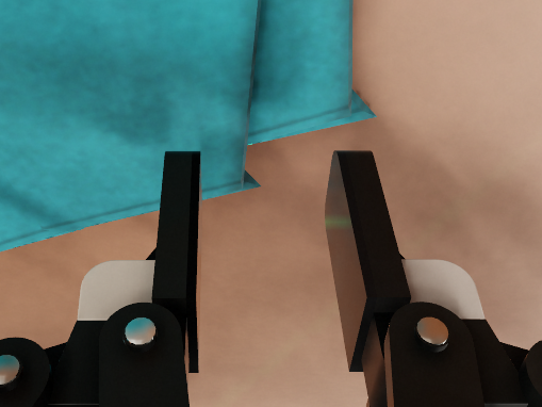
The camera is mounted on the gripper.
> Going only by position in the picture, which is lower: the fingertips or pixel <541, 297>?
Pixel <541, 297>.
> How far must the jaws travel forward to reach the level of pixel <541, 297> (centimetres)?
Around 5.4 cm.
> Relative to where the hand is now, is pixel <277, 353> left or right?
Right.
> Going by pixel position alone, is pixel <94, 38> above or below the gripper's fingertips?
Above.
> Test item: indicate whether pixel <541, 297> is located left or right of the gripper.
Right.
